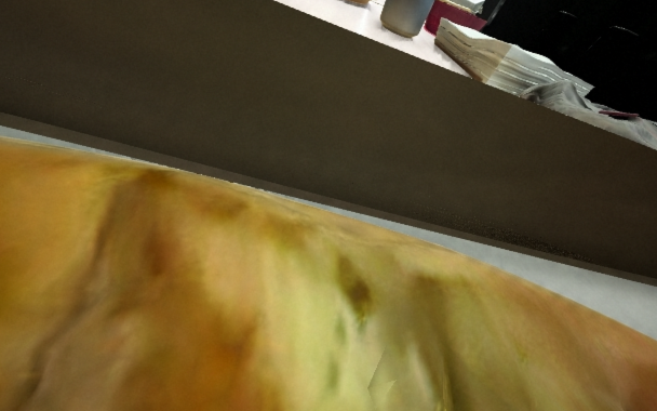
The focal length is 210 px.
Which object lies further away from the lens, the spot at 279,279 or the spot at 561,196?
1. the spot at 561,196 2. the spot at 279,279
1. the spot at 561,196
Camera-to-spot at 15,73 range?
1. 2 centimetres 2. 5 centimetres 3. 3 centimetres
2. 5 centimetres
Of the two, the spot at 296,375 and the spot at 510,209, which one is farther back?
1. the spot at 510,209 2. the spot at 296,375
1. the spot at 510,209
The spot at 460,207 — depth?
1. 7 centimetres 2. 3 centimetres
1. 7 centimetres
